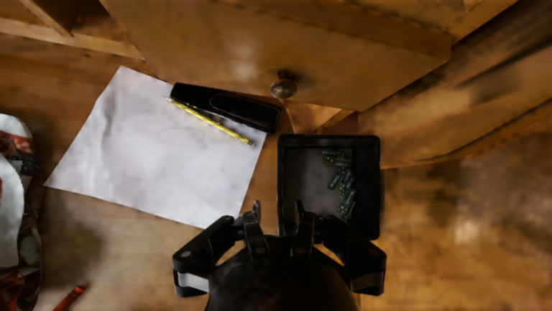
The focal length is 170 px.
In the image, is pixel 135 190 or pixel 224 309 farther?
pixel 135 190

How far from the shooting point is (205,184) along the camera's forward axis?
0.932ft

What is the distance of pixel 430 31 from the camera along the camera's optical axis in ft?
0.340

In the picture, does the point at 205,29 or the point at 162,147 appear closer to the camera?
the point at 205,29

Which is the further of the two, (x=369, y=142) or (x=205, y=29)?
(x=369, y=142)

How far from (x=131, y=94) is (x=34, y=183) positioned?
18.3cm

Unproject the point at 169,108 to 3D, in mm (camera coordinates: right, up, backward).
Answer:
(-189, 83, -294)

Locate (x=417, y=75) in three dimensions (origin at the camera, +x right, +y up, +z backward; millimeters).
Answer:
(105, 59, -123)

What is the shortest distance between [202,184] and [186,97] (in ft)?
0.495

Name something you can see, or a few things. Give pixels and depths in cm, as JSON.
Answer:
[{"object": "large battery", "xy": [341, 175], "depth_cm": 29.7}, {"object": "red crayon", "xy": [66, 301], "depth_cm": 22.1}, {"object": "yellow pencil", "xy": [203, 116], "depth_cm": 29.5}, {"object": "white paper sheet", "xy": [133, 137], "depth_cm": 27.5}, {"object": "black stapler", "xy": [271, 113], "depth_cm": 29.6}]

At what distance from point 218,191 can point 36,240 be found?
244mm

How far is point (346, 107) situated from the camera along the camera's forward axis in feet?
0.579

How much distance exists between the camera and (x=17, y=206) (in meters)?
0.218

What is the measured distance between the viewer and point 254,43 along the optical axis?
10.5cm

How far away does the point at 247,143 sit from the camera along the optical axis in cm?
30.5

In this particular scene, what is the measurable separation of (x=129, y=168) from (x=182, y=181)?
3.20 inches

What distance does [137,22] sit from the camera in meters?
0.096

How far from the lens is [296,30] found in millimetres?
94
